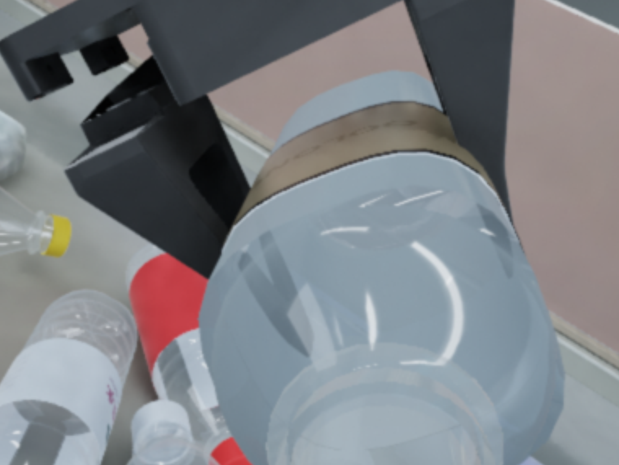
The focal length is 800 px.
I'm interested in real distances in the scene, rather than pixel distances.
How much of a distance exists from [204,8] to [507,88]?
0.209ft

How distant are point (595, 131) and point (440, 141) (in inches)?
16.15

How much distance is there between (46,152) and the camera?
0.798 metres

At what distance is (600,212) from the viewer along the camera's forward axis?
0.541m

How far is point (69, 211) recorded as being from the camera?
2.283 feet

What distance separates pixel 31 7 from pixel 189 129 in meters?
0.606

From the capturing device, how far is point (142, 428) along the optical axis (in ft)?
1.348

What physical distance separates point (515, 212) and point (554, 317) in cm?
7.8

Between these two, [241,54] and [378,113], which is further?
[378,113]

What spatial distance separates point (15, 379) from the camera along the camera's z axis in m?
0.379

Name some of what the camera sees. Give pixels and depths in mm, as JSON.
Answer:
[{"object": "grey bottle", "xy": [419, 287], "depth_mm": 123}]

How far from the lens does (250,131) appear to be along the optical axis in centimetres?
65.7

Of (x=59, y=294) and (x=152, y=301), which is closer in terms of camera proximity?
(x=152, y=301)

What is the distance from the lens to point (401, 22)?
59.9 cm

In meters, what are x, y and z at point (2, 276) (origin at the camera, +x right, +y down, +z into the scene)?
(-0.211, 0.030, 0.550)

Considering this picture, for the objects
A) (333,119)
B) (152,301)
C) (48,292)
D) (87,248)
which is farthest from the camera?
(87,248)

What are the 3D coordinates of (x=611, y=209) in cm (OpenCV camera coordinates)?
(20.4, -1.5, 53.8)

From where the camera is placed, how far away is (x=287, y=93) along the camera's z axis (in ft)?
2.127
